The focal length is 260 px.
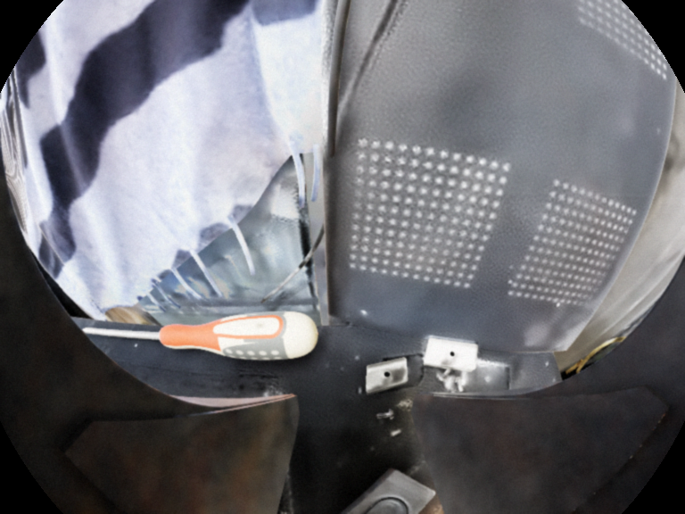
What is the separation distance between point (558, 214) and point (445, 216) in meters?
0.064

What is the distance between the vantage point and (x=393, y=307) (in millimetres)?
162

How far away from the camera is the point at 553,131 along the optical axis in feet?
0.269

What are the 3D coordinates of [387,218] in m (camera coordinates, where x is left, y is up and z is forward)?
(-0.023, 0.020, 0.130)

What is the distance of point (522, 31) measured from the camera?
6.2 centimetres

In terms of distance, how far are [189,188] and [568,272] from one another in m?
0.243

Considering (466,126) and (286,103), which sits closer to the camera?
(466,126)

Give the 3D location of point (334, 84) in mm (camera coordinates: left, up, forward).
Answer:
(3, 63, 82)

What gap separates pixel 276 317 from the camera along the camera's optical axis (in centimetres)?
14.9

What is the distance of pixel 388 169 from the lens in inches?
4.56

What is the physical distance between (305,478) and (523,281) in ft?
0.560

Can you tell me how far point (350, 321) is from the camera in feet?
0.589

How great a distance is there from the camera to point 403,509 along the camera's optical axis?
89mm

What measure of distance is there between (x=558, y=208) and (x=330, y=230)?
12.5cm

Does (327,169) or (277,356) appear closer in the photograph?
(327,169)

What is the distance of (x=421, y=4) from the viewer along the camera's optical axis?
6.9 cm

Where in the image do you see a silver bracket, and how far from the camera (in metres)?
[444,360], 0.154 metres

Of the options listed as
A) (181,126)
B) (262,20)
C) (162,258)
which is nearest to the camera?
(262,20)
